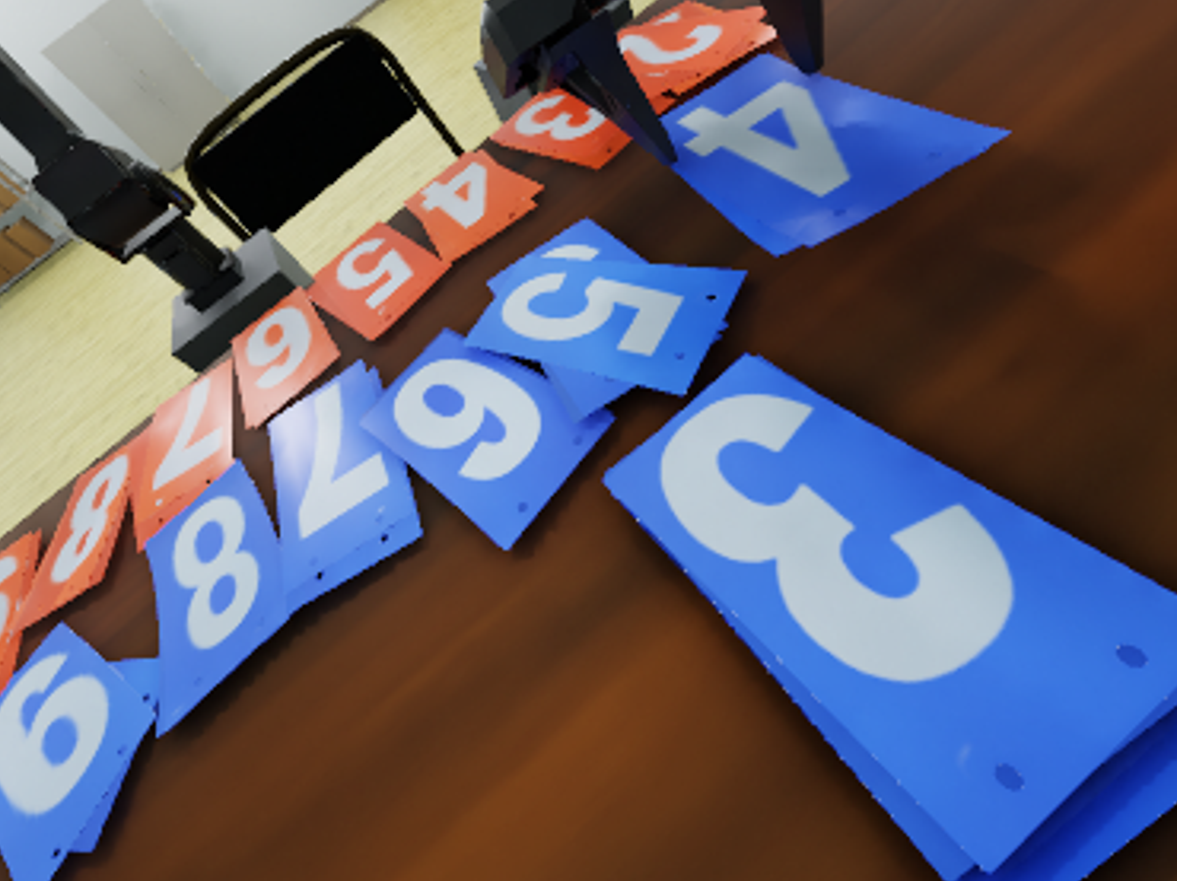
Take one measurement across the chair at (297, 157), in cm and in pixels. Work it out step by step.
True span ≈ 43.5 cm
Edge pixels: (213, 214), (413, 81)
Span in the image = √((413 − 213)² + (214 − 81)²) = 240 px
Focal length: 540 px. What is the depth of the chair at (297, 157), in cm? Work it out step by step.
Distance = focal length × true span / span in the image = 540 × 43.5 / 240 = 97.9 cm
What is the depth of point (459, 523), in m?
0.26
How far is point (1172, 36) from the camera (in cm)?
23.9
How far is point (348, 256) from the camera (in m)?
0.48
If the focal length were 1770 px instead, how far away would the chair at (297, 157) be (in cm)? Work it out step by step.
Distance = focal length × true span / span in the image = 1770 × 43.5 / 240 = 320.8 cm
